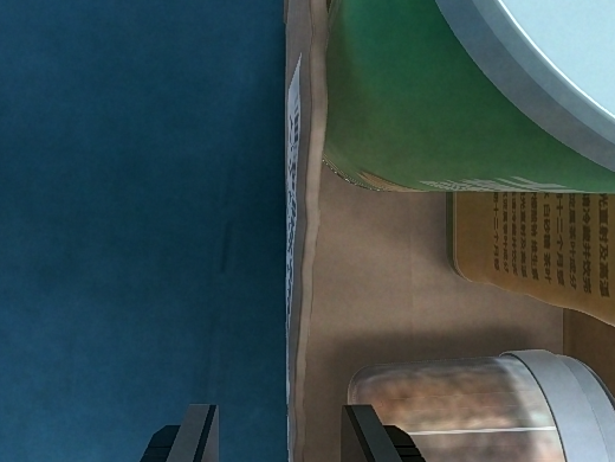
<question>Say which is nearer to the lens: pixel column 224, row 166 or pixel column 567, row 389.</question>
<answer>pixel column 567, row 389</answer>
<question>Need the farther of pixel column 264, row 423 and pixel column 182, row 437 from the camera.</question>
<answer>pixel column 264, row 423</answer>
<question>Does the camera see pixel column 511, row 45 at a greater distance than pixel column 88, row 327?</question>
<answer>no</answer>
